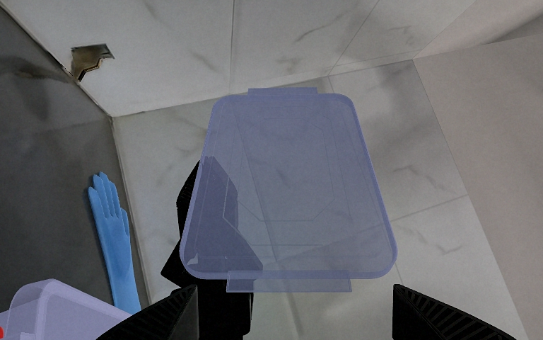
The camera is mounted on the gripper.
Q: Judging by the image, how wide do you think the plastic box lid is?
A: 145 mm
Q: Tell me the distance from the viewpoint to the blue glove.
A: 490 mm
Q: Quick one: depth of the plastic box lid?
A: 248 mm
